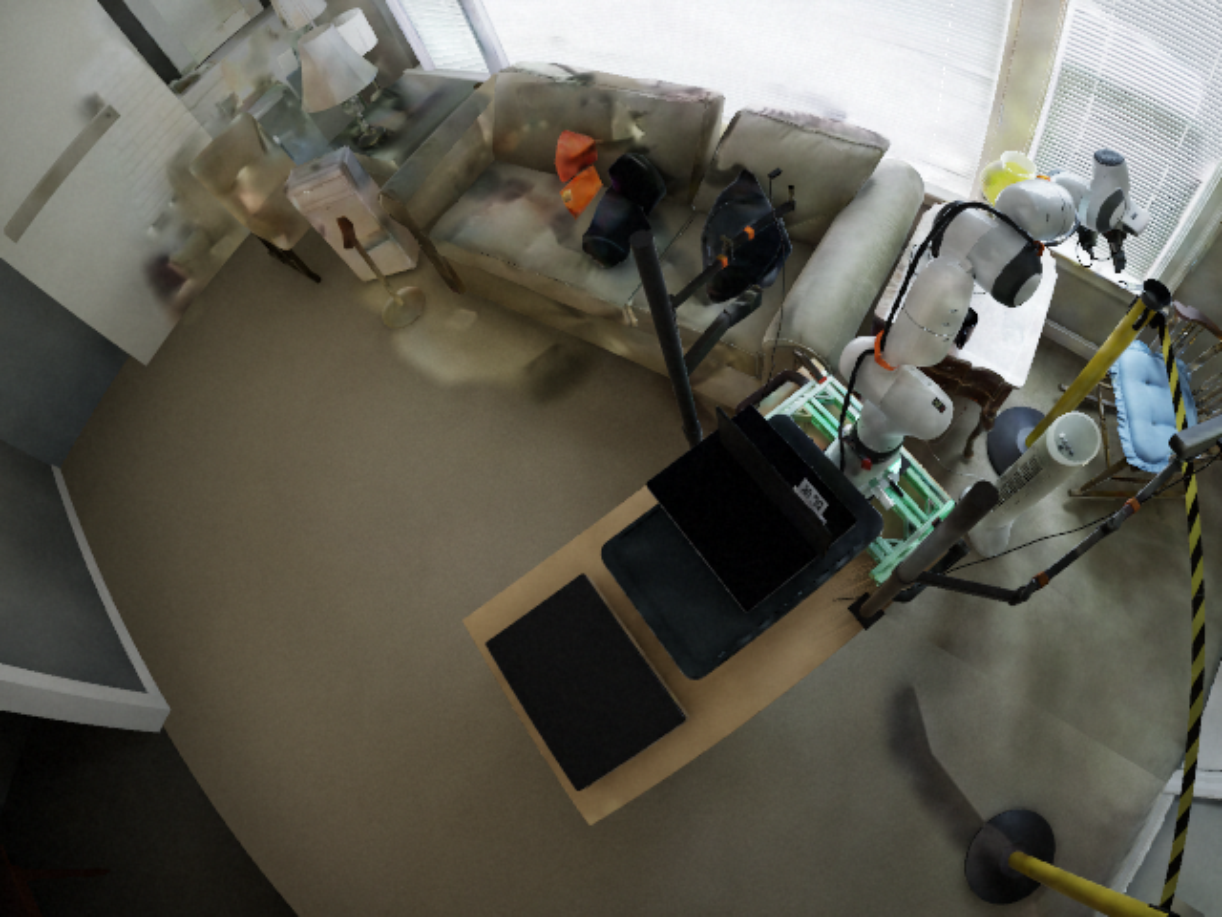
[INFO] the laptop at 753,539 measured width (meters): 0.35
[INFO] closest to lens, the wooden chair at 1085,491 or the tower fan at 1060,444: tower fan
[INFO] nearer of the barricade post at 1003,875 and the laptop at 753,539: laptop
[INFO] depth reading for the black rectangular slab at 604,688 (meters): 1.30
